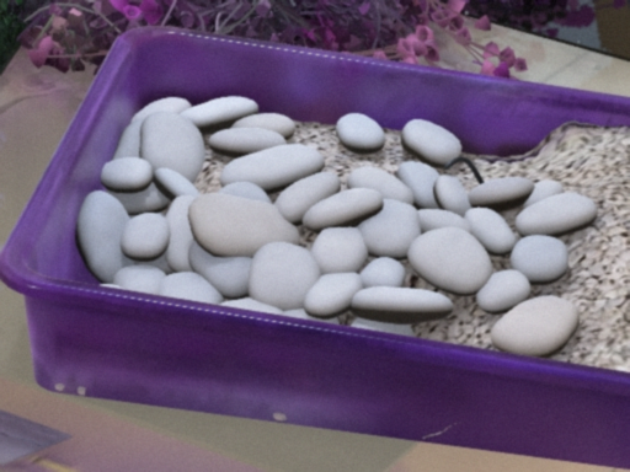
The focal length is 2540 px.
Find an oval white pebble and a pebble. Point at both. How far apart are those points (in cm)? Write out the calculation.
Oval white pebble: at (567, 216), depth ≈ 98.0 cm
Pebble: at (503, 282), depth ≈ 95.2 cm
Gap in the image plane ≈ 3.6 cm
Depth gap = 98.0 − 95.2 = 2.8 cm
Distance = √(gap in the image plane² + depth gap²) = √(3.6² + 2.8²) = 4.6 cm
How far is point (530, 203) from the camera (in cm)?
99.7
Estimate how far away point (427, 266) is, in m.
0.96
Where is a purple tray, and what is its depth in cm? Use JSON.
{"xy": [575, 420], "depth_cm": 88.9}
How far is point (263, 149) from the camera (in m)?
1.04
